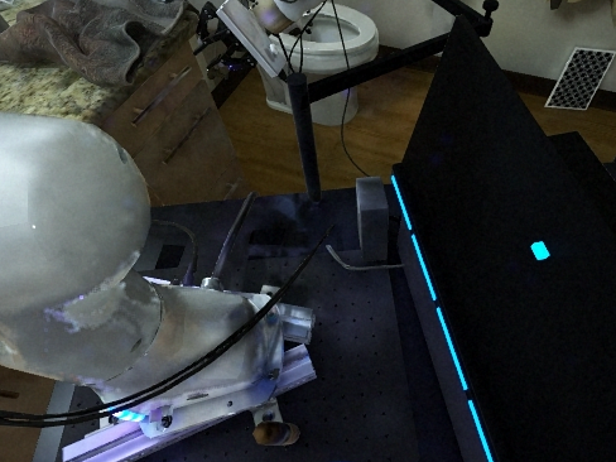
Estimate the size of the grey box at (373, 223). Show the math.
True span ≈ 13.2 cm
Edges: (371, 176), (375, 260)
Span in the image = √((375 − 371)² + (260 − 176)²) = 84 px
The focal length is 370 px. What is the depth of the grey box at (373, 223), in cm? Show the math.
Distance = focal length × true span ÷ span in the image = 370 × 13.2 ÷ 84 = 58.1 cm
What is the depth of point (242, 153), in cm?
171.3
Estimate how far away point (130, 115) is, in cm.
77.4
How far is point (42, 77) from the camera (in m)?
0.709
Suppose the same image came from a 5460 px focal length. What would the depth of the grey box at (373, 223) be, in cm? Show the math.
Distance = focal length × true span ÷ span in the image = 5460 × 13.2 ÷ 84 = 858.0 cm
